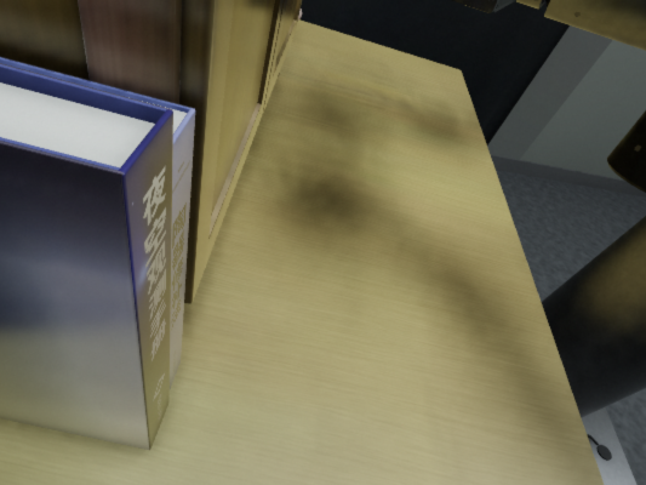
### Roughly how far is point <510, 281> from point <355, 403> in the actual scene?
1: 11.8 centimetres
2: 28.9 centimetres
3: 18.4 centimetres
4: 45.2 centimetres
2

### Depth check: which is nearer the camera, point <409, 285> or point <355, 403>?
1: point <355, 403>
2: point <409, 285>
1

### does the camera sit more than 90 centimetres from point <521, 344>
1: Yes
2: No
2

